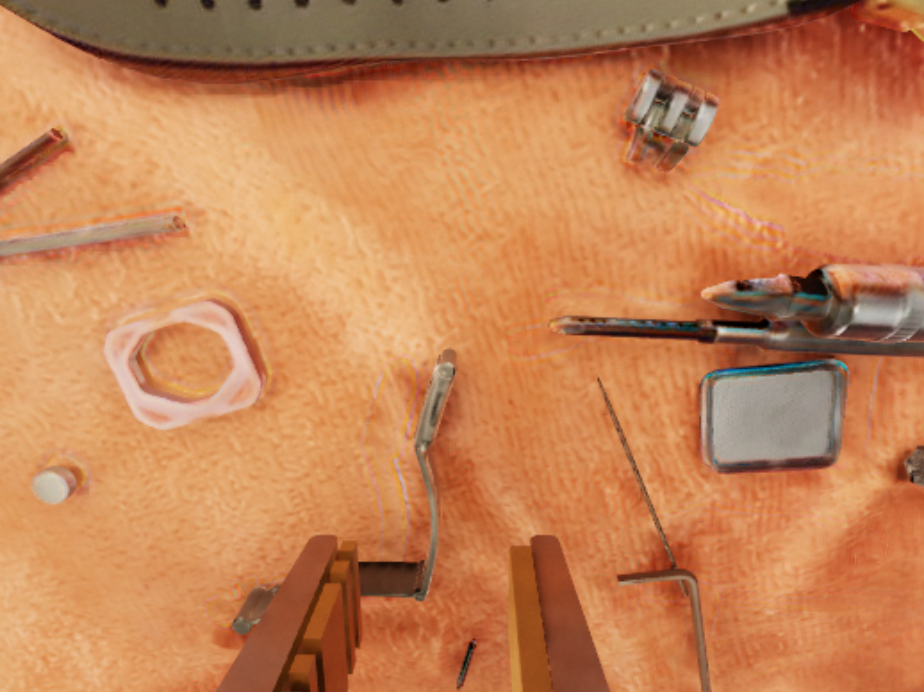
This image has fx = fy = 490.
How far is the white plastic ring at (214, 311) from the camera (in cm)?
8.5
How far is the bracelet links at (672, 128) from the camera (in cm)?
7.3
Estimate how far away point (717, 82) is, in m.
0.08
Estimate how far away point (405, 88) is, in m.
0.07
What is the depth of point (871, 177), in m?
0.08
